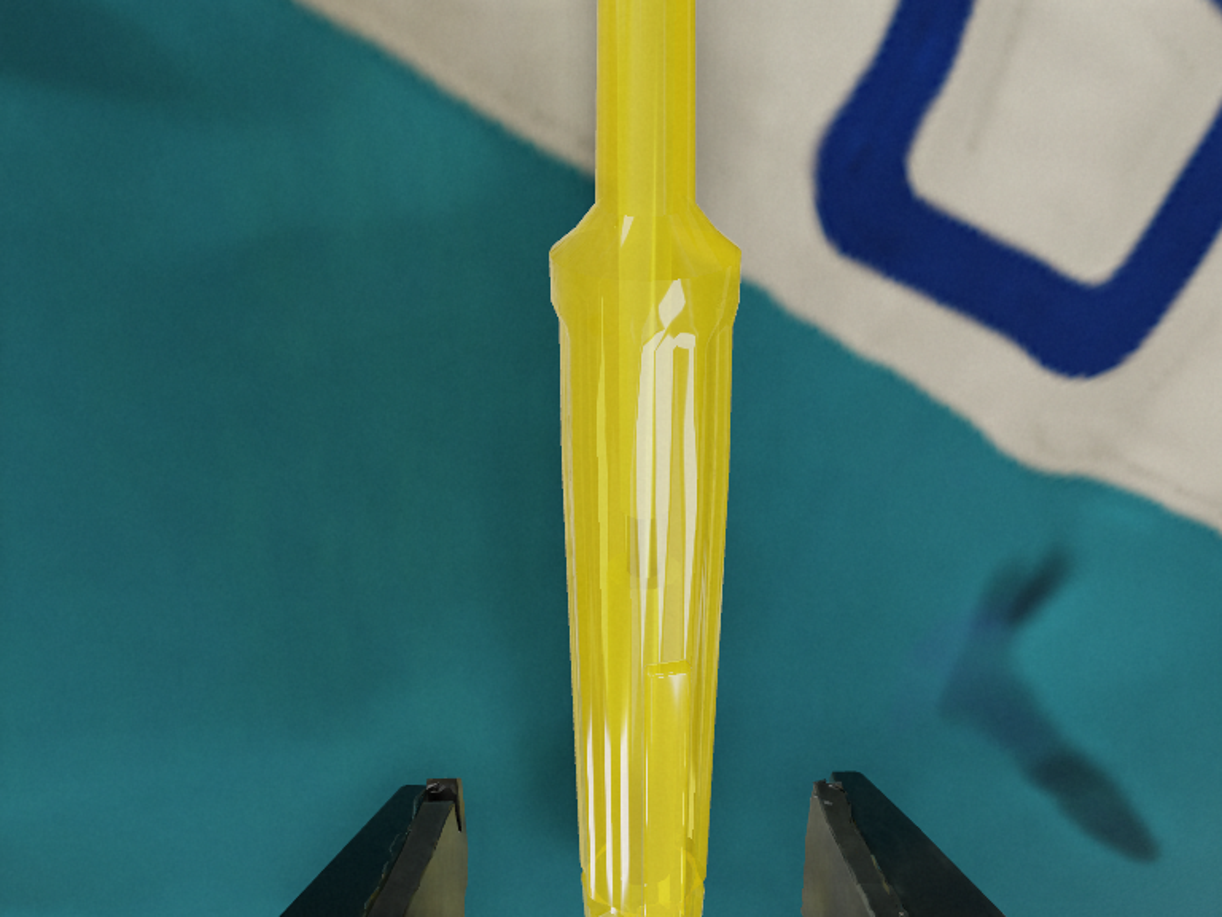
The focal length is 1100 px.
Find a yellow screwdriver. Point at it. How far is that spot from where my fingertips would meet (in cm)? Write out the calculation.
Where the fingertips would meet: pixel (633, 835), depth ≈ 9.7 cm
Yellow screwdriver: pixel (659, 416), depth ≈ 8.0 cm
Forward = object depth - fingertip depth = 8.0 - 9.7 = -1.7 cm
Right of the fingertips ≈ 0.2 cm
Down from the fingertips ≈ -3.6 cm
Straight-line distance = sqrt(forward^2 + right^2 + down^2) = sqrt((-1.7)^2 + 0.2^2 + (-3.6)^2) = 4.0 cm
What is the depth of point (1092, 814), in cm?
13.6
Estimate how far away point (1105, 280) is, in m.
0.104
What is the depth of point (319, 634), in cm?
10.2
